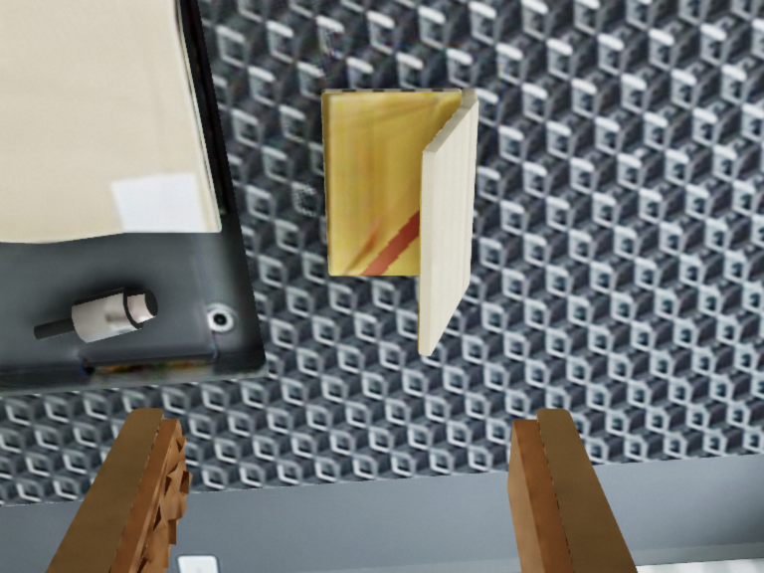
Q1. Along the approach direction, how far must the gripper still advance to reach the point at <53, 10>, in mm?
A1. Approx. 62 mm.

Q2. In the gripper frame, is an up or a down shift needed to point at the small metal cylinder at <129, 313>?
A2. Shift down.

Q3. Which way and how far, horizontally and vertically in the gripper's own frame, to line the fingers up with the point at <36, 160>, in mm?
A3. Go 60 mm to the left and 16 mm up.

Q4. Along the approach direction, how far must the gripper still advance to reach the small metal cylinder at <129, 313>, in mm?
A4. Approx. 67 mm.

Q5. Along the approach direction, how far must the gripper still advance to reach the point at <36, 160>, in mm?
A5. Approx. 63 mm.

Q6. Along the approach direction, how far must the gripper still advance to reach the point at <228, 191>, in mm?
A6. Approx. 74 mm.

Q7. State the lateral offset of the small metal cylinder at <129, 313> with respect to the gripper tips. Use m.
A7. Probably 0.048 m to the left.

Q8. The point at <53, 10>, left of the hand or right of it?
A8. Left for the point at <53, 10>.

